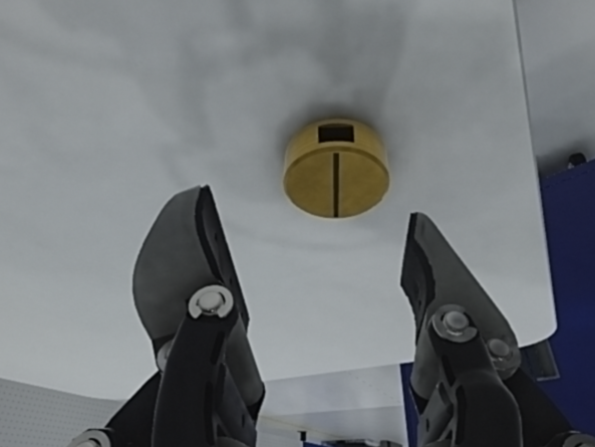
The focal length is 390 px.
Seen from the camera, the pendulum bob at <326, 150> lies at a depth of 5 in.
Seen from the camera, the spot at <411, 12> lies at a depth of 4 in.
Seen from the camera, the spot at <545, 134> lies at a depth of 41 in.
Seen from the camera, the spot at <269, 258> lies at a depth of 9 in.
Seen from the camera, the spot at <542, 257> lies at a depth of 8 in.
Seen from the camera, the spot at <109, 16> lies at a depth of 5 in.
